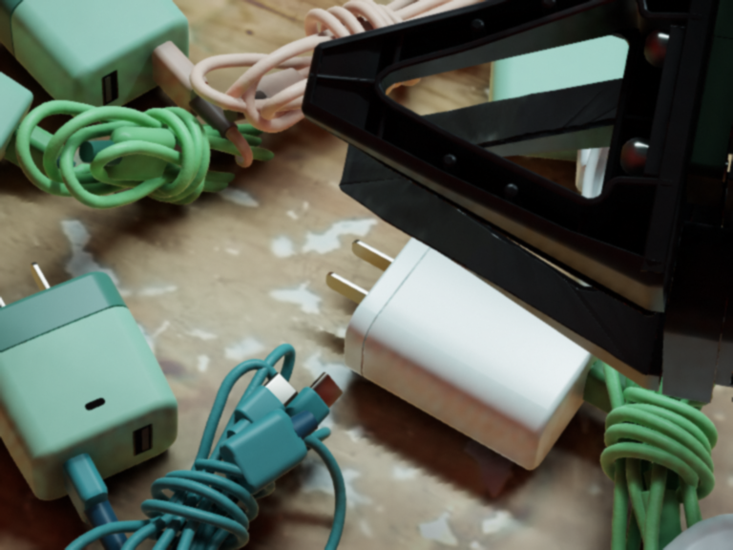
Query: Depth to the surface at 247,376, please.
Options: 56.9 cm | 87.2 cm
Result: 56.9 cm
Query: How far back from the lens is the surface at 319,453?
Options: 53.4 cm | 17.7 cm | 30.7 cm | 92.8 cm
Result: 53.4 cm
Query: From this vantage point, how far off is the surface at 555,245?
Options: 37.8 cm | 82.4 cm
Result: 37.8 cm
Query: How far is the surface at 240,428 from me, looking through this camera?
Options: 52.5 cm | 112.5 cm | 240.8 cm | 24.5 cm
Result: 52.5 cm
